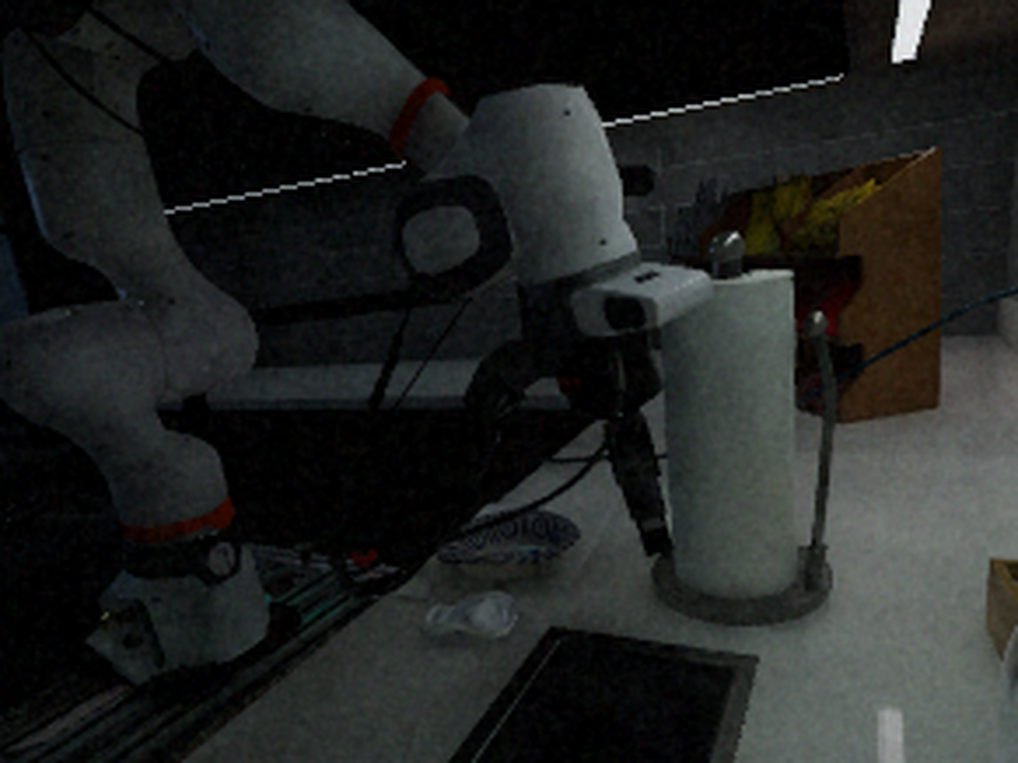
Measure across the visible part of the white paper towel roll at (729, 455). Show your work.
Actual span: about 28.1 cm
Opposite edges: (729, 280), (729, 597)
Span in pixels = 597 - 280 = 317 px
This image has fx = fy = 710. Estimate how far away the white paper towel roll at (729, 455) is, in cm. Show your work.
Distance from the camera = focal length * actual span / span in pixels = 710 * 28.1 / 317 = 62.9 cm
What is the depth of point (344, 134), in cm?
200.8
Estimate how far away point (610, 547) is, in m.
0.82
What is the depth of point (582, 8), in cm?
163.6
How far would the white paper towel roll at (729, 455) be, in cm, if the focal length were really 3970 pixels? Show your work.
Distance from the camera = focal length * actual span / span in pixels = 3970 * 28.1 / 317 = 351.9 cm
